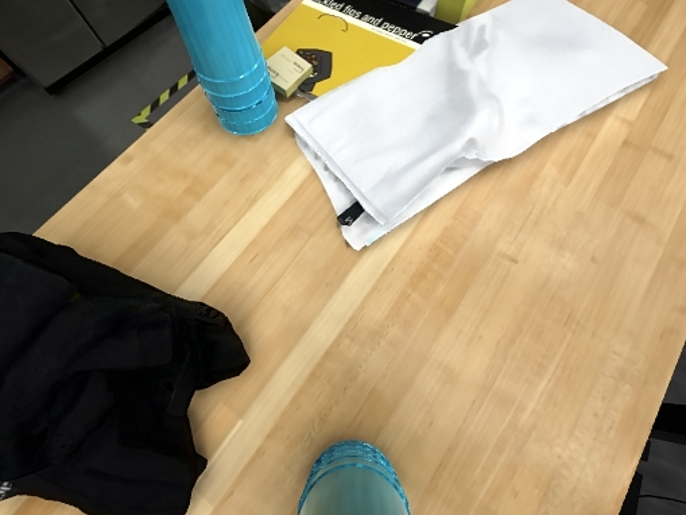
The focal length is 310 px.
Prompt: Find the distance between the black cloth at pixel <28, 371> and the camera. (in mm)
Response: 173

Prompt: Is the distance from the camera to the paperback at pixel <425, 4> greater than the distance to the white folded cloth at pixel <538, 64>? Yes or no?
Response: Yes

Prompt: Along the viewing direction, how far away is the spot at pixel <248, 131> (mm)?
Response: 372

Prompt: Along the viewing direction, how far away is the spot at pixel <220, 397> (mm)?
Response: 271

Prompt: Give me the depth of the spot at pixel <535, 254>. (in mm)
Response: 315

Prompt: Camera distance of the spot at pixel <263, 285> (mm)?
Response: 308

